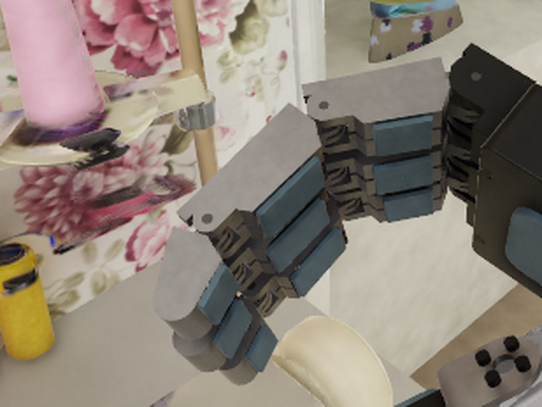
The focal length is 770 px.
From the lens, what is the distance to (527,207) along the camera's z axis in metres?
0.27

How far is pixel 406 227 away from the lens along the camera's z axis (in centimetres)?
135.3

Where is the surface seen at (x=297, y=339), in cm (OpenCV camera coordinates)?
(1.7, 7.5, 44.0)

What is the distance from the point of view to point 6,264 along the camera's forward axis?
2.221 feet

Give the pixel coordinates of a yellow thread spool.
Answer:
[7, 264]

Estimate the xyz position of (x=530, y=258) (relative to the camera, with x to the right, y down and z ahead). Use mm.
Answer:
(104, 23, 298)

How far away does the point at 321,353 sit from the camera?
1.397ft

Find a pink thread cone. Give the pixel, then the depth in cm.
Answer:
(53, 99), 54.4 cm

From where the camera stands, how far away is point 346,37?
139.9 centimetres

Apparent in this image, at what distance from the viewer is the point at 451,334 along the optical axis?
5.535 feet

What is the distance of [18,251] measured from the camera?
69.6 cm

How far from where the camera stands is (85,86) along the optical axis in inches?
21.69
